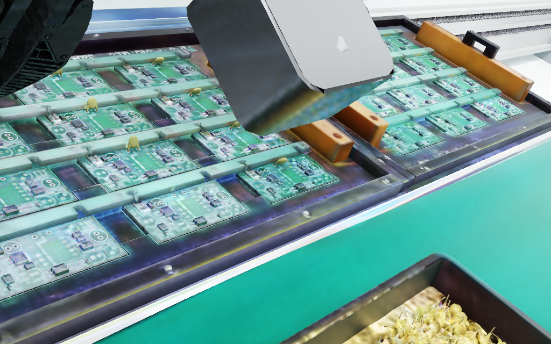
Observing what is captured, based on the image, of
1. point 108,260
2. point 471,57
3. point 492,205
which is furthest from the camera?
point 471,57

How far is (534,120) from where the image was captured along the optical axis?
0.641 meters

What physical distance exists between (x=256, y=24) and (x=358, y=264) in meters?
0.212

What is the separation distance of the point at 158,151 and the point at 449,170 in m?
0.234

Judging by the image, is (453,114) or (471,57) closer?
(453,114)

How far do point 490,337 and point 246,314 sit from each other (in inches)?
4.89

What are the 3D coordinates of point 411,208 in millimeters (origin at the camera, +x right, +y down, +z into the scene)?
(85, 23, 416)

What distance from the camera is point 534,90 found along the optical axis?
43.32 inches

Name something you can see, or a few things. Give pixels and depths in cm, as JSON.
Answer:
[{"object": "green circuit board", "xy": [190, 203], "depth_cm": 37.5}]

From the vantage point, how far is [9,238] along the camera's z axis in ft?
1.013

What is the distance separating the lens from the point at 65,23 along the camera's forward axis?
1.005 feet

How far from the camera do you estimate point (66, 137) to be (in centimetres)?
38.9

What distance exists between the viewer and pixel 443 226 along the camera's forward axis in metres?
0.426

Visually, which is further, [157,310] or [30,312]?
[157,310]

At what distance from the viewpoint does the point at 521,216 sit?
1.577 ft

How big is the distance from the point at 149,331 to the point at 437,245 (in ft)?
0.687

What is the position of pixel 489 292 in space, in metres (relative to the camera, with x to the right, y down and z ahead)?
(0.106, 0.060, 0.329)

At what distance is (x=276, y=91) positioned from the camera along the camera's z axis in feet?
0.576
